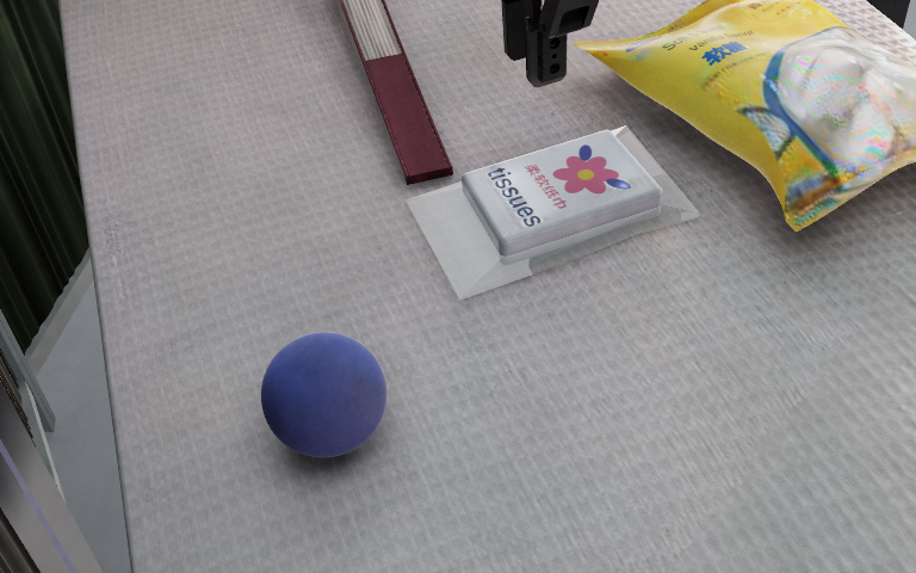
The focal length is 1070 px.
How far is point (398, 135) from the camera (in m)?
0.713
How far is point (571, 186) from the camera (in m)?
0.642
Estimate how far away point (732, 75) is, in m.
0.661
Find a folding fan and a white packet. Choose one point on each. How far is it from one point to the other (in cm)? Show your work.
Folding fan: at (412, 156), depth ≈ 69.7 cm
White packet: at (488, 217), depth ≈ 62.8 cm
Difference in the image plane ≈ 6.5 cm
Depth difference = 69.7 - 62.8 = 6.9 cm
Straight-line distance = √(difference in the image plane² + depth difference²) = √(6.5² + 6.9²) = 9.5 cm
